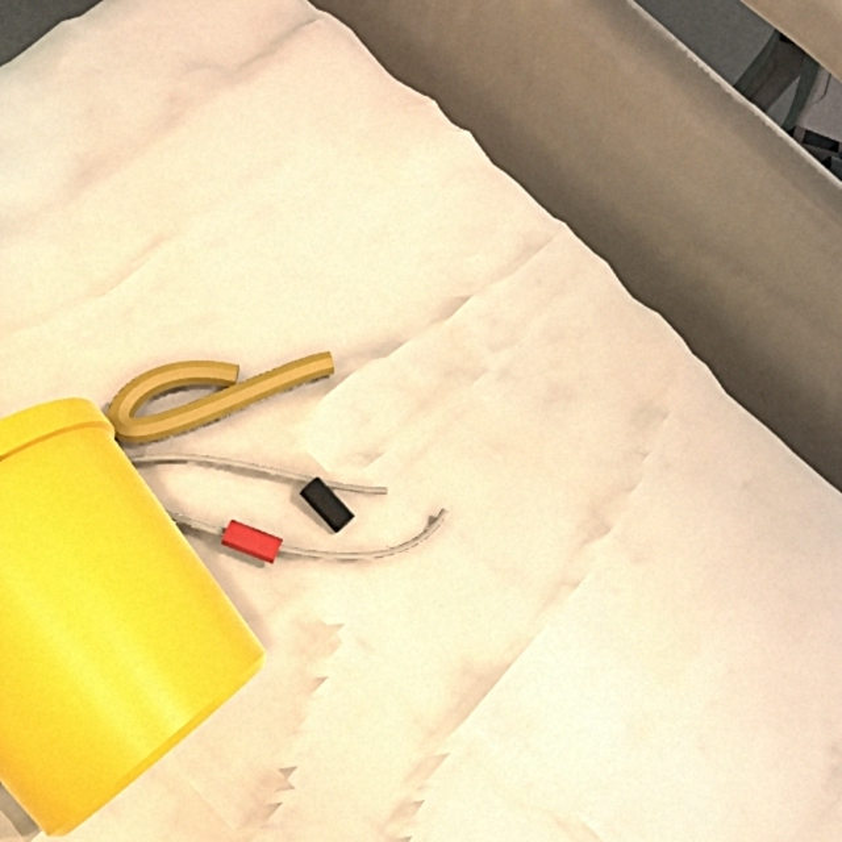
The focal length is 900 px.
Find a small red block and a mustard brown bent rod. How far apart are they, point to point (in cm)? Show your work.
Small red block: at (232, 537), depth ≈ 45.7 cm
Mustard brown bent rod: at (183, 375), depth ≈ 48.0 cm
Gap in the image plane ≈ 8.9 cm
Depth gap = 48.0 − 45.7 = 2.3 cm
Total distance = √(gap in the image plane² + depth gap²) = √(8.9² + 2.3²) = 9.2 cm
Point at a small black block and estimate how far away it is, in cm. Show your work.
Location: (333, 513)
Opposite edges: (306, 484), (347, 524)
Size in the image = √((347 − 306)² + (524 − 484)²) = 57 px
Actual size ≈ 3.0 cm
Depth = focal length × actual size / size in the image = 900 × 3.0 / 57 = 47.4 cm
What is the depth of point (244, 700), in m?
0.451
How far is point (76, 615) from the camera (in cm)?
33.3
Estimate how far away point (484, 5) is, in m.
0.570
